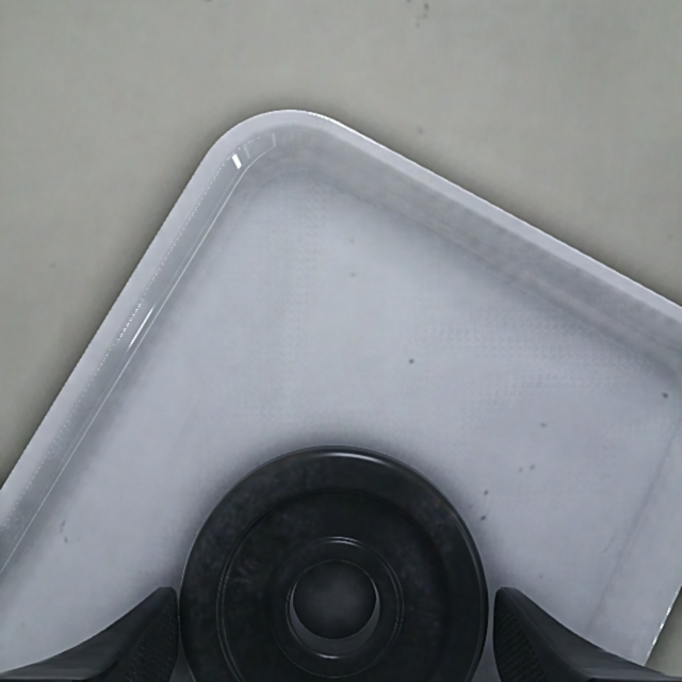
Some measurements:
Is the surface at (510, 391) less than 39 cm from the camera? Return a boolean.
true
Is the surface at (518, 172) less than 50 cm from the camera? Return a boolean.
true
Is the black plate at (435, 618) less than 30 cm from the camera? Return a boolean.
true
